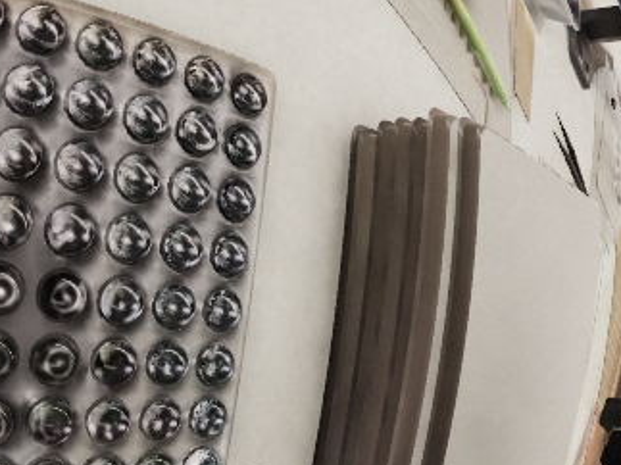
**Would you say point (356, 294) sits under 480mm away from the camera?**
Yep

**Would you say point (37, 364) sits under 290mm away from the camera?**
Yep

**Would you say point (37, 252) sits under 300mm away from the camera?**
Yep

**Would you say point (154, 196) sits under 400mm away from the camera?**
Yep

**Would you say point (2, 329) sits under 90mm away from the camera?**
Nope

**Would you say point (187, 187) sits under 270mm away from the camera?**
Yep

